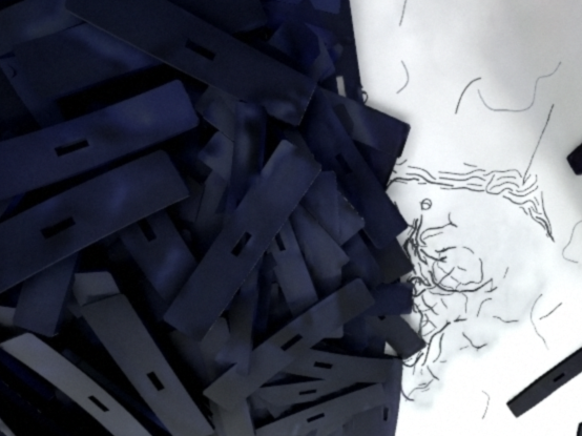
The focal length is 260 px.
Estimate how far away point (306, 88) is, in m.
0.12
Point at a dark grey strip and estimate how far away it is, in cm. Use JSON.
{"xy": [185, 313], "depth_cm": 11.5}
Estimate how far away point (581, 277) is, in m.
0.19
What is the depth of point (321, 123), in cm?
13.5
